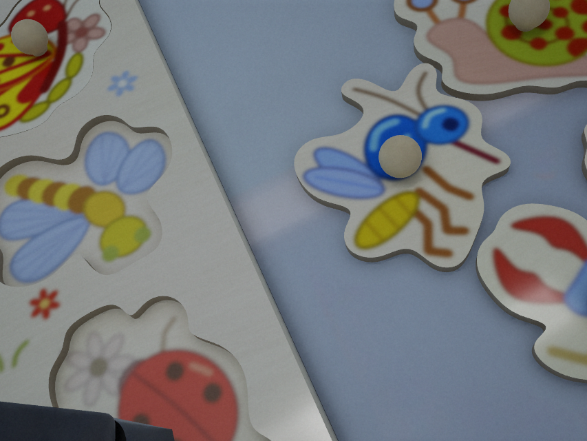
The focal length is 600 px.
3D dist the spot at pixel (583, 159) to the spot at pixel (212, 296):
11 centimetres
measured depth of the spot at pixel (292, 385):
15 centimetres
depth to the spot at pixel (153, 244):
18 centimetres
